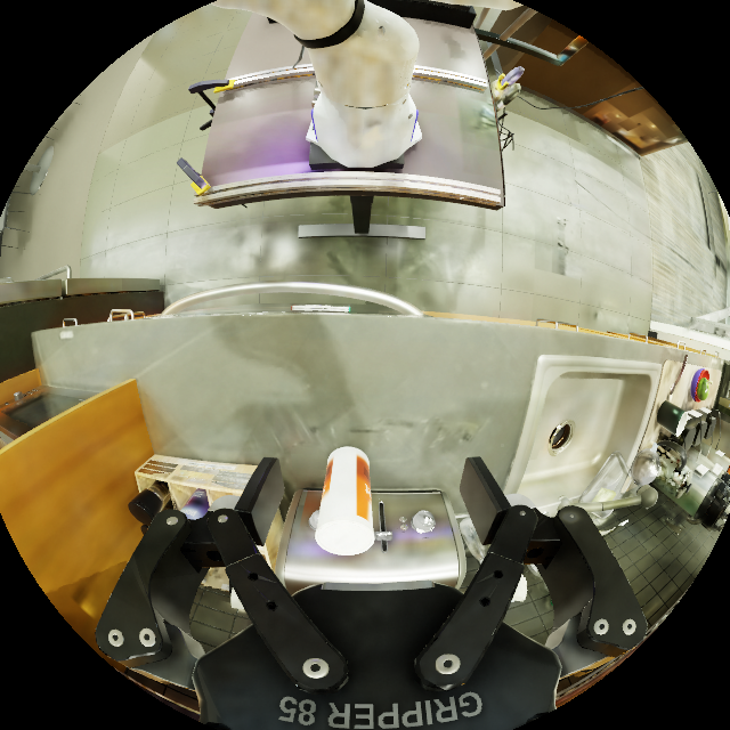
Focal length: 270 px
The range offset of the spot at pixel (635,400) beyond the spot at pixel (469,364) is 0.093 m.
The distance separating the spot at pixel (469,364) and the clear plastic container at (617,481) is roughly 0.735 m.
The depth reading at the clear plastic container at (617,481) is 0.535 m.
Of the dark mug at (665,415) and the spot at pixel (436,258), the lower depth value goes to the dark mug at (665,415).
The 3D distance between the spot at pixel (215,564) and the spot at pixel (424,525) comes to 0.386 m.
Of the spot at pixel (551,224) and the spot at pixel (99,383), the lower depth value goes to the spot at pixel (99,383).
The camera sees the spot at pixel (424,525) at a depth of 0.372 m.
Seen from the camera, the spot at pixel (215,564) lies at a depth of 0.067 m.
